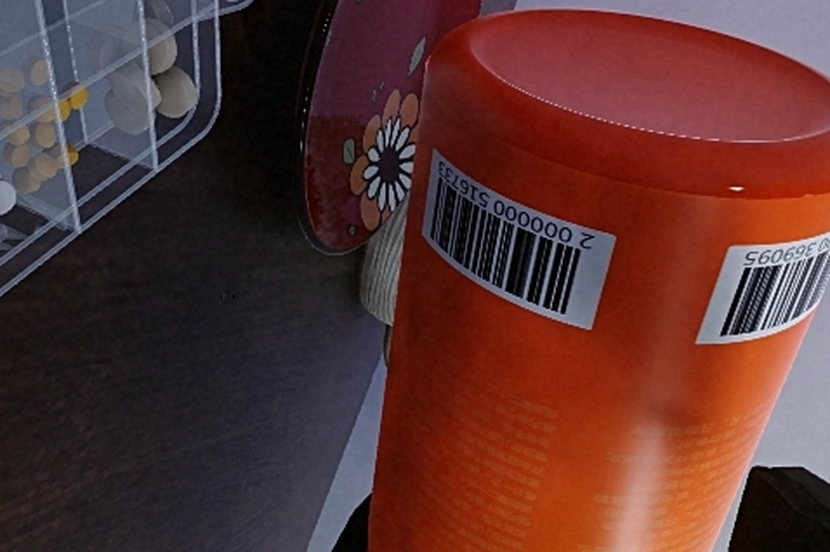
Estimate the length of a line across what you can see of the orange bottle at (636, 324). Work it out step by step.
True size ≈ 4.8 cm
Edge pixels: (395, 294), (800, 345)
Apparent size = √((800 - 395)² + (345 - 294)²) = 408 px
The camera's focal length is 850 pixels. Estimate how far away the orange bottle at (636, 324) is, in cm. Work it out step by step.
Depth = focal length · true size / apparent size = 850 · 4.8 / 408 = 10.0 cm
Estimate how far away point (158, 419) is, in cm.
28.6
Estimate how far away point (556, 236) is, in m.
0.086
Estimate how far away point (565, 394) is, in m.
0.094
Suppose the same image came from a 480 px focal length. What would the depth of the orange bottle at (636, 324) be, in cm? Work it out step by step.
Depth = focal length · true size / apparent size = 480 · 4.8 / 408 = 5.6 cm
